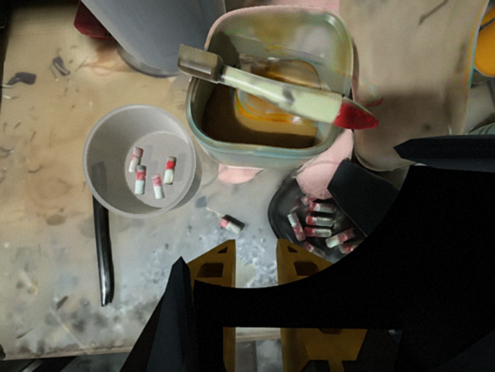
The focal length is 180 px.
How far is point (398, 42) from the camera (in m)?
0.146
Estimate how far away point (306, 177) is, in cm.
17.1
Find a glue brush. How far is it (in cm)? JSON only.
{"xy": [187, 64], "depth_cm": 11.3}
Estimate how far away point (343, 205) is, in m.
0.163
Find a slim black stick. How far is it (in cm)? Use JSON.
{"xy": [105, 296], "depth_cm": 17.4}
